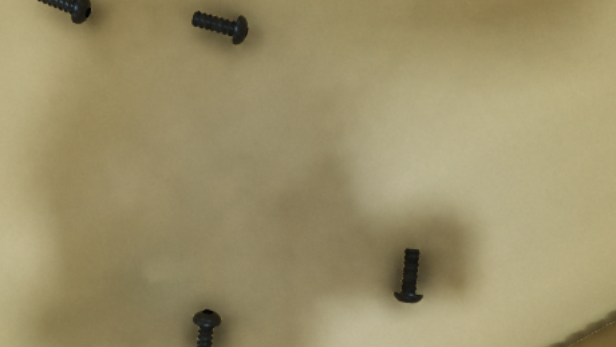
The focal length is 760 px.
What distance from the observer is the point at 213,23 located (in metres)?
0.263

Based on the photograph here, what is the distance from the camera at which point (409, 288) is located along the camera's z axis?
0.274 m

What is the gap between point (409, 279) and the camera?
27.4 cm

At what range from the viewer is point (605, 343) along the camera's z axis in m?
0.274

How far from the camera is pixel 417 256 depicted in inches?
10.86

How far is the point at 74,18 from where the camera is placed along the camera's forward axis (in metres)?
0.257

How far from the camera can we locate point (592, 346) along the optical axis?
27.7 centimetres
